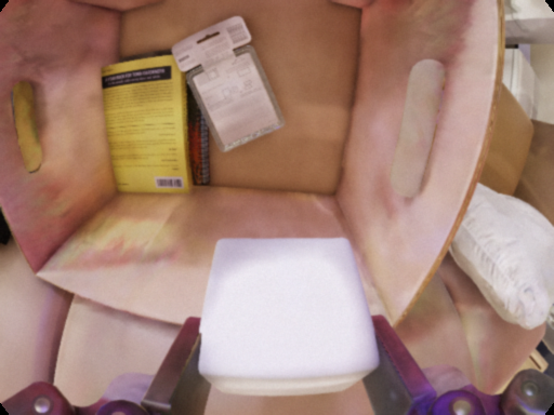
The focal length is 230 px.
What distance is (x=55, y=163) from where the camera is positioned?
0.627 feet

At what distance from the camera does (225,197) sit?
1.150 feet

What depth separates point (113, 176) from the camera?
0.318m

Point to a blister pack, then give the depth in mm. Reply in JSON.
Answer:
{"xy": [218, 90], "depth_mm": 267}

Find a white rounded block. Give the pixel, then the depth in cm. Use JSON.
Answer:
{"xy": [278, 286], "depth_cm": 6.8}

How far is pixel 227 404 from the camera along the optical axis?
15.2 centimetres

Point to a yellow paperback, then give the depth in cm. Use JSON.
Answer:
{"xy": [149, 160], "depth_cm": 31.6}

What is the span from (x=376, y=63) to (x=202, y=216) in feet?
0.959

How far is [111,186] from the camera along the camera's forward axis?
31.8 centimetres

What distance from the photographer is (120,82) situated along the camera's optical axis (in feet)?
0.820

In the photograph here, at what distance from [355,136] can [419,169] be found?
166 millimetres

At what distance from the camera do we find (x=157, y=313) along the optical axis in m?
0.164

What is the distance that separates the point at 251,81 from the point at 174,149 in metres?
0.146

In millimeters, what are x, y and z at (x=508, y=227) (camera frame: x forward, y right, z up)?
(252, 385, -33)

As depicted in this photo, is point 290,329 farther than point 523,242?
No

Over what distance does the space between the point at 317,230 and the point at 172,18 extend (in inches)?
14.79

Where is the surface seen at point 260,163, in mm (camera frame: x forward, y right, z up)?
(360, -26, 68)

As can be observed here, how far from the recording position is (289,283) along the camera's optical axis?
0.227 ft

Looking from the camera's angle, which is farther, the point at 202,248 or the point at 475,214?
the point at 475,214

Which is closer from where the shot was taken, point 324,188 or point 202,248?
point 202,248
